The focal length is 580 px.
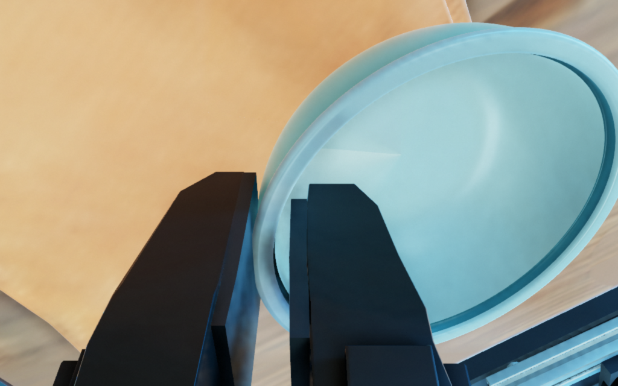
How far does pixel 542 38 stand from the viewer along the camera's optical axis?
0.268 ft

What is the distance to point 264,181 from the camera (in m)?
0.094

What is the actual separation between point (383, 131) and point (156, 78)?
55 millimetres

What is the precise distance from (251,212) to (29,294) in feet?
0.344

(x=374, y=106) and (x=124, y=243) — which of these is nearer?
(x=374, y=106)

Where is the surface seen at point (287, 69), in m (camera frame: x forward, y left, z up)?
(0.141, 0.005, 0.030)

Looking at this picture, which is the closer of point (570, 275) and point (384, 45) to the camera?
point (384, 45)

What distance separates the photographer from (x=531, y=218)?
4.89 inches

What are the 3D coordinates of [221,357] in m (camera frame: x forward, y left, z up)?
(0.073, 0.011, -0.021)

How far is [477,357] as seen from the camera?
1.278ft

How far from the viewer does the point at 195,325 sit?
0.068 metres

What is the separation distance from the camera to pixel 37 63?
12.2cm

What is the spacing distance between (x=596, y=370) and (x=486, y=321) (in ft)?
0.994

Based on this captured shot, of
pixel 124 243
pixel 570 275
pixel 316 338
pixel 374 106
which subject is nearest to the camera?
pixel 316 338

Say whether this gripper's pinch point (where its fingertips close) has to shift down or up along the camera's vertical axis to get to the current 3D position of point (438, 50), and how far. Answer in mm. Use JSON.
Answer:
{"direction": "up", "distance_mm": 23}

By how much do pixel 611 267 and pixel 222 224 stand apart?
24.4cm

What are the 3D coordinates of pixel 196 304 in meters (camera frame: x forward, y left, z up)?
(0.070, 0.014, -0.014)

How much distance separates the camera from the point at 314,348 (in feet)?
0.228

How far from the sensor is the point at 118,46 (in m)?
0.125

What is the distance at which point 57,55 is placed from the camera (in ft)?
0.401

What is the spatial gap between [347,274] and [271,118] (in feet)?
0.257

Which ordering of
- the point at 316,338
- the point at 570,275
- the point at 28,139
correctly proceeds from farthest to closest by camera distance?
the point at 570,275
the point at 28,139
the point at 316,338

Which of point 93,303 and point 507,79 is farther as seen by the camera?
point 93,303

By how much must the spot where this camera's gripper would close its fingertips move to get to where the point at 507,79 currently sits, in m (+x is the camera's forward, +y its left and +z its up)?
(0.005, -0.043, 0.025)

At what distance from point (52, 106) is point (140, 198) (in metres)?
0.034

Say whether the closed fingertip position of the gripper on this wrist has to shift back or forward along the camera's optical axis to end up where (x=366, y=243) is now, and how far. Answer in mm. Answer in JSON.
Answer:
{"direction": "back", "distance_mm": 21}

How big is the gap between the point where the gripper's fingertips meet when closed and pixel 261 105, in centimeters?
4.9
